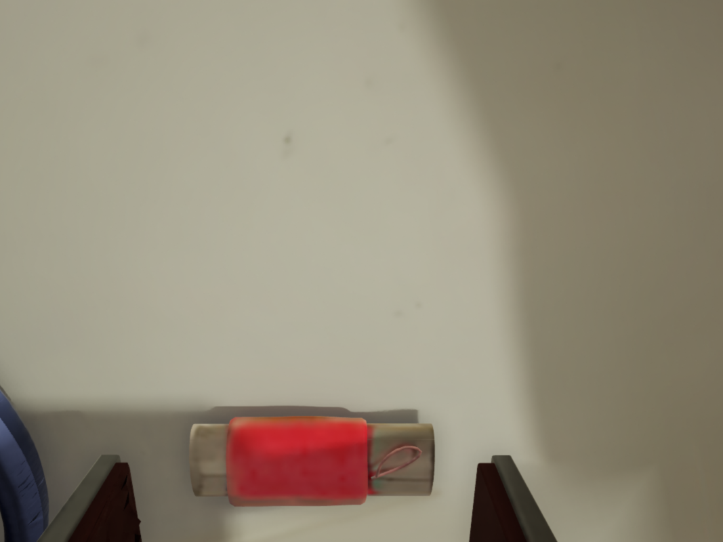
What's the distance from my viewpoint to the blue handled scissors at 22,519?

0.104 metres

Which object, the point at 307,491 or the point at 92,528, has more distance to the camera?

the point at 307,491

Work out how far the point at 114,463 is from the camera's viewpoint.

0.093 metres

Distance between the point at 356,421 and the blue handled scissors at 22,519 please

0.073 metres

